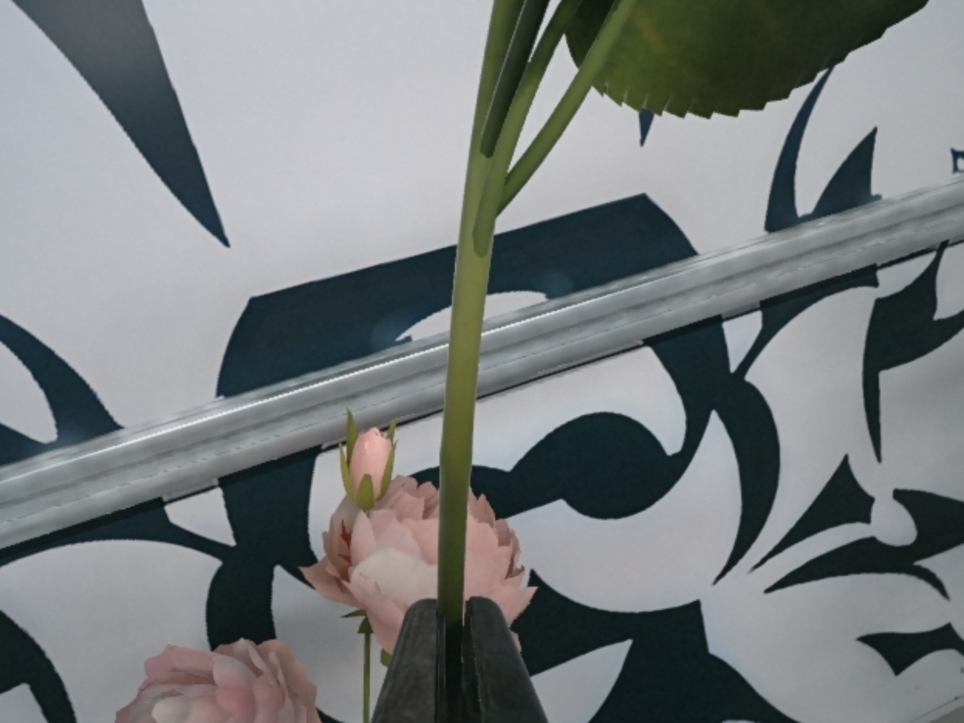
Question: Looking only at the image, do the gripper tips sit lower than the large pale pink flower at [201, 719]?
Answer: no

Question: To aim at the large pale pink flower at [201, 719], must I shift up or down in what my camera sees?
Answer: down

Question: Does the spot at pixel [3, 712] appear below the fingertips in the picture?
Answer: yes

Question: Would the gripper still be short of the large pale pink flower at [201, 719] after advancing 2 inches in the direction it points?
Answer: no

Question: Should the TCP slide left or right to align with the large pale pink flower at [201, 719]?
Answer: left

